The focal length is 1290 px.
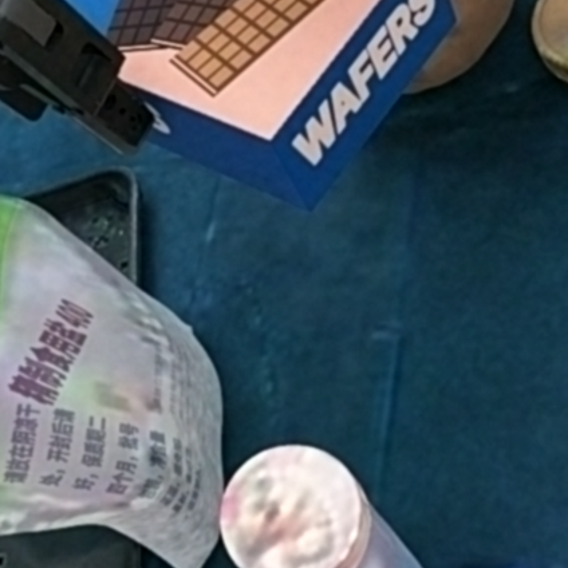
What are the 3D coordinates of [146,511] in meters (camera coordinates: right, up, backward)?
(-0.057, -0.095, -0.534)

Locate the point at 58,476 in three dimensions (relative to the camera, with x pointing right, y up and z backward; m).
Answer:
(-0.092, -0.078, -0.517)

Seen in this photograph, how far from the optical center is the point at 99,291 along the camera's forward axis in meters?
0.576

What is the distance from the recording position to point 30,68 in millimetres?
427

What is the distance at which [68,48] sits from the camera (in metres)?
0.432

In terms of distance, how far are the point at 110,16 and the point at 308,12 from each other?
88 millimetres

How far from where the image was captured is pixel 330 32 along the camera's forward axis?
1.543ft

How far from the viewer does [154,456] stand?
544mm

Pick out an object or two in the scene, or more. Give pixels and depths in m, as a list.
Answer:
- white bag (70, 338): 0.551 m

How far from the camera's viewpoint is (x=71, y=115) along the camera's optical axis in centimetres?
47.3

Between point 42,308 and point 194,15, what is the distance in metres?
0.142

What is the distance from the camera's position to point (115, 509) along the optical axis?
525mm

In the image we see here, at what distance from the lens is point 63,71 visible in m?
0.434
